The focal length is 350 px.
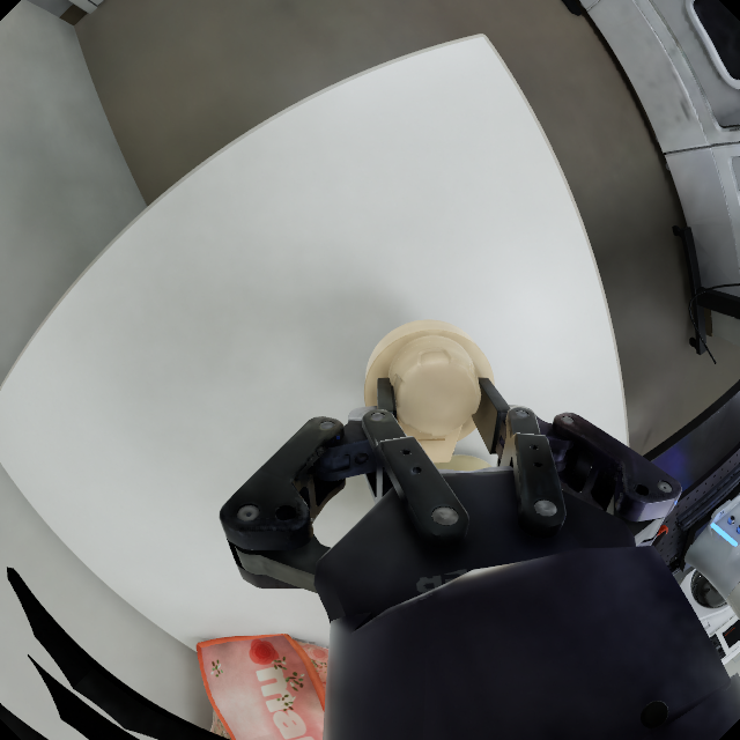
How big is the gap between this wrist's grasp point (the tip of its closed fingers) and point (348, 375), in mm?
96

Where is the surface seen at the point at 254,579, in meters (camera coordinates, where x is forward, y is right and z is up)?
(0.082, -0.032, -0.058)

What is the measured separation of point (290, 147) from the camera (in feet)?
0.652

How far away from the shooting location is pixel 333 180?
20.9 cm

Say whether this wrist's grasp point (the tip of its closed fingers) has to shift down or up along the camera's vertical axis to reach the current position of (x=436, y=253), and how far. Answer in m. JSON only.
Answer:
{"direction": "up", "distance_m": 0.092}

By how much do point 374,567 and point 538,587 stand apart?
4.1 centimetres

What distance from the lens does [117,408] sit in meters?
0.265

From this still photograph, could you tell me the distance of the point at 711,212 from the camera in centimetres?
79.6

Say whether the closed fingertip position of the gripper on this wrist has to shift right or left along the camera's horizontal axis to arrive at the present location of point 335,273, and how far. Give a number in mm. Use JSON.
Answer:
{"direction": "left", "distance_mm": 54}

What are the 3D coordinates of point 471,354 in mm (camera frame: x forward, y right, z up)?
(167, 50, 8)

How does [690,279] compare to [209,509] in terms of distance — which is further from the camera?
[690,279]

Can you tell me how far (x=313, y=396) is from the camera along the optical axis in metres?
0.263

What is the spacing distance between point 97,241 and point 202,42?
2.841 feet

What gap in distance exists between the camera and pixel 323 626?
15.25 inches

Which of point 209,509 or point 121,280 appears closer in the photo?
point 121,280

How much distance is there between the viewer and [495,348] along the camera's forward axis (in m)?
0.252

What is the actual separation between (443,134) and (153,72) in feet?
4.711

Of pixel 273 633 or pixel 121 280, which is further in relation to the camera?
pixel 273 633

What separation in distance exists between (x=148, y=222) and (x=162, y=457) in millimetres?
208

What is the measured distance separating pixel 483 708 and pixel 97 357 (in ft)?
1.125

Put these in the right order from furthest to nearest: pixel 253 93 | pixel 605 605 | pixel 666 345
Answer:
pixel 666 345 → pixel 253 93 → pixel 605 605

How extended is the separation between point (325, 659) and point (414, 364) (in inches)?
19.30

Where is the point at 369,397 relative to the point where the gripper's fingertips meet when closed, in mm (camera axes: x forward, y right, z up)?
(4, -32, -1)

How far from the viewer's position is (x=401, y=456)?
0.096 m

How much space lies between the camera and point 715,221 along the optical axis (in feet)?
2.630

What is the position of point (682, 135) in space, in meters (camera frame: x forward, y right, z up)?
(0.722, 1.176, 0.881)

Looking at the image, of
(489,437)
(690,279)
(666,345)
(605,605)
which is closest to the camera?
(605,605)
